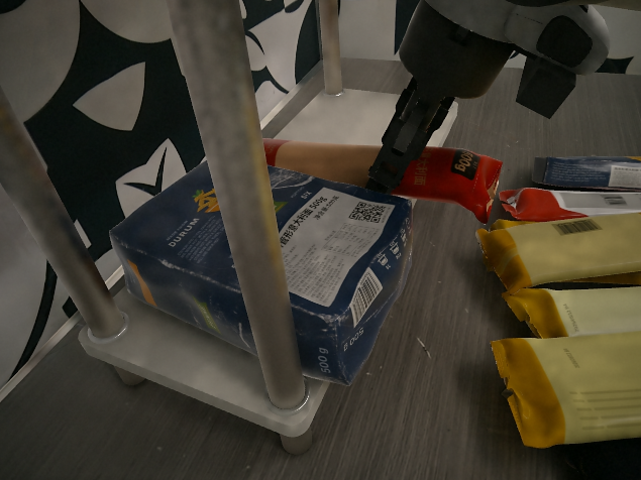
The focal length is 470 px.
**Report the depth value at pixel (x=530, y=257).**
~42.0 cm.

**depth from camera for pixel (x=367, y=289)**
~29.8 cm.

**How far would I have to move to get from the yellow pasta bag located at (x=610, y=254) to the long blue spaghetti packet located at (x=607, y=176) in a straight line?**
~14.2 cm.

